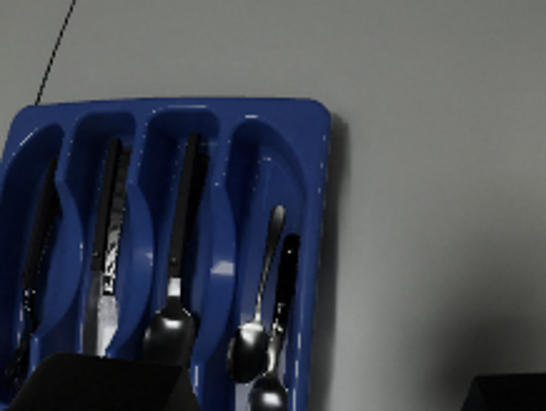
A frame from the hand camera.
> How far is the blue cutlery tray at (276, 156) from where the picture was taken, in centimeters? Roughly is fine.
38 cm
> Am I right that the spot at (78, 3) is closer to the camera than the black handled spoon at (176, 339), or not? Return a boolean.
false
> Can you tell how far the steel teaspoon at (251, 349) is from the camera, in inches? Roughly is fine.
13 in
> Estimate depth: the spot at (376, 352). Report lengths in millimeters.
330 mm
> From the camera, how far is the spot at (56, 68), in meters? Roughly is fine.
0.46 m
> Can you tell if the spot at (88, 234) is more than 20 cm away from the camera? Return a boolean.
true
